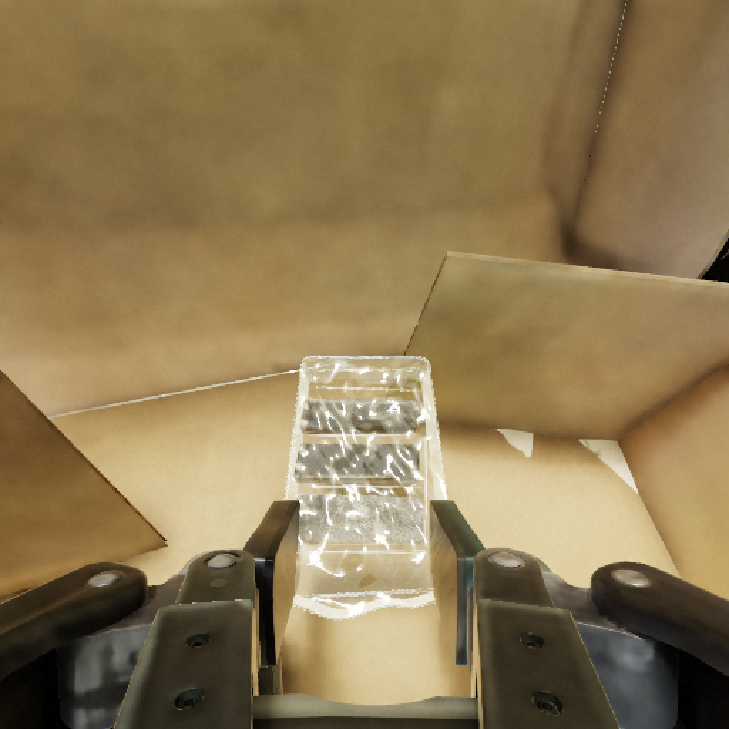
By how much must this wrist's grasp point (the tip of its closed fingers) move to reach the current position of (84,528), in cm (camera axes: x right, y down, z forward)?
(-8.5, 0.2, 1.1)

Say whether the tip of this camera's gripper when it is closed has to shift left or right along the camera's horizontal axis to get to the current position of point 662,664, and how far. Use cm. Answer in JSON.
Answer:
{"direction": "right", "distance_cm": 4.4}

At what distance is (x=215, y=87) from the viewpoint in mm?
140

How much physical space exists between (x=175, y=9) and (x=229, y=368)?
120mm

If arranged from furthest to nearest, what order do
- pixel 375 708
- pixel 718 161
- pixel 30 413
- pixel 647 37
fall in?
1. pixel 647 37
2. pixel 718 161
3. pixel 30 413
4. pixel 375 708

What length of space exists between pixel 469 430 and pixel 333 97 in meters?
0.13

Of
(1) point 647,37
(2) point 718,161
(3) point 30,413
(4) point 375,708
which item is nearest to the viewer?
(4) point 375,708

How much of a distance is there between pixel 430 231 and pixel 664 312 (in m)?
0.09

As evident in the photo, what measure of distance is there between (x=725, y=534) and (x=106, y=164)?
232 millimetres

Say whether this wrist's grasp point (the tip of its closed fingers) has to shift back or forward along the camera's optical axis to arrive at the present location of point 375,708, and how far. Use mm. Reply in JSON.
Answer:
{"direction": "back", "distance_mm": 75}

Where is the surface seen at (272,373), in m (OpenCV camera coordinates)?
(-0.040, 0.004, 0.197)

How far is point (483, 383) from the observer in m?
0.16

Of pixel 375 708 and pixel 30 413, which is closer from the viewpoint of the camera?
pixel 375 708

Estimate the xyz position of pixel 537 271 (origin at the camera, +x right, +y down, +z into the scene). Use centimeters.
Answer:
(4.5, -2.4, 11.7)

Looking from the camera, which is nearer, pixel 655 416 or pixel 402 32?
pixel 402 32

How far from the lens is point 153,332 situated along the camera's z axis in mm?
174

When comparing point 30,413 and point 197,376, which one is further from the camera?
point 197,376

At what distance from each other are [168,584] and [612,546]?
0.16 metres

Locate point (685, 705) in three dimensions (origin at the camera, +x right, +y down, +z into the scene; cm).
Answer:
(5.1, 5.4, 7.1)

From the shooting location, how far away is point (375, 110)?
155 mm

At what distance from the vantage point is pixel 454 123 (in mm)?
163

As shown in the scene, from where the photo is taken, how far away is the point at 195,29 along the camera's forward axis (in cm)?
13.2

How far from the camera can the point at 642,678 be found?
0.220 ft

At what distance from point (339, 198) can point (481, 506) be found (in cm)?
12.8

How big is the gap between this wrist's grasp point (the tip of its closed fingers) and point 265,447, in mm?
69

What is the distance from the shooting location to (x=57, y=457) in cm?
11.5

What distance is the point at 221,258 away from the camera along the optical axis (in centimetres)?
16.7
